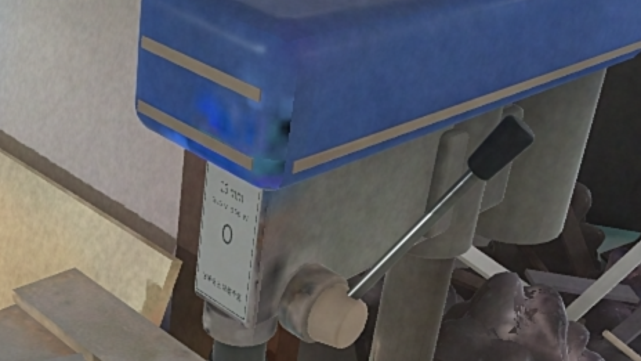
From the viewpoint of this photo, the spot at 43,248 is 1350 mm away.
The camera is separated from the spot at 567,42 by 872 mm.
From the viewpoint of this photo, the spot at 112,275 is 1270 mm away.
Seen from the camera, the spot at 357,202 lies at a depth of 793 mm.
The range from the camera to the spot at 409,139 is 729 mm.
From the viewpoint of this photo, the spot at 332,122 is 635 mm away.
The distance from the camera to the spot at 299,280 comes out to 750 mm.
